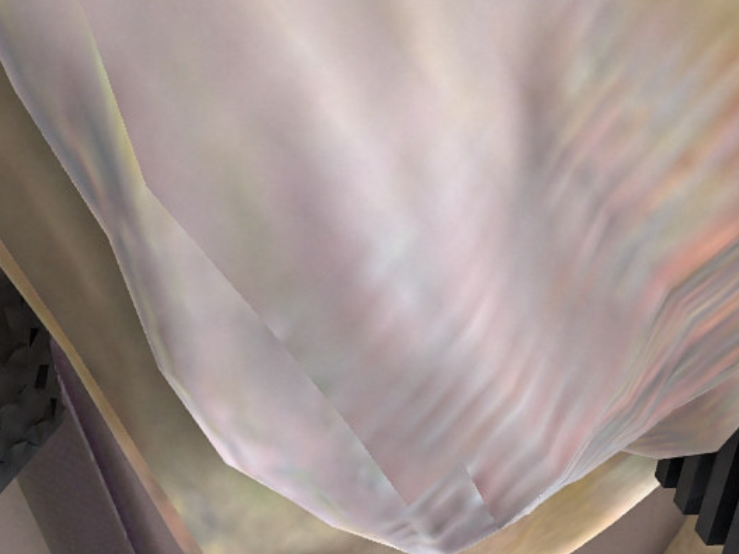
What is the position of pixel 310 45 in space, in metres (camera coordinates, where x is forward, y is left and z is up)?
(0.027, 0.003, 0.013)

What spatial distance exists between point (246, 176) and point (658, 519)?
0.171 m

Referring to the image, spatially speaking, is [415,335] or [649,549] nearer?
[415,335]

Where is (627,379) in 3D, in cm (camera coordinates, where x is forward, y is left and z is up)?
(3.1, -1.6, -0.6)

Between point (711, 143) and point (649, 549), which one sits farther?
point (649, 549)

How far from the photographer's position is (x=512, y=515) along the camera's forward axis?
0.033 meters

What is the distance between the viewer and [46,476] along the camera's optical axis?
0.445 ft

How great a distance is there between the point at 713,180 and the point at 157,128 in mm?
32

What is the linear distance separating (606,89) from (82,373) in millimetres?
48

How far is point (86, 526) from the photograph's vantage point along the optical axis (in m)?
0.142

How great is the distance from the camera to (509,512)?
0.107ft

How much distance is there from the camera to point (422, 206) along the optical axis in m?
0.029

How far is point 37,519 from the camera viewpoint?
0.141 metres

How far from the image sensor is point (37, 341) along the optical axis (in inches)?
2.50

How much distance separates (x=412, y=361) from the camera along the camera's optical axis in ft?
0.100

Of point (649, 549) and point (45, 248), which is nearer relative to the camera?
point (45, 248)

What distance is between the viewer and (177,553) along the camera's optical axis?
15.5 cm

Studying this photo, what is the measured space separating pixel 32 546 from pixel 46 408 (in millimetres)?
123

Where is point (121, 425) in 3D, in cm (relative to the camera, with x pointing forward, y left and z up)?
(4.6, 2.2, -1.3)
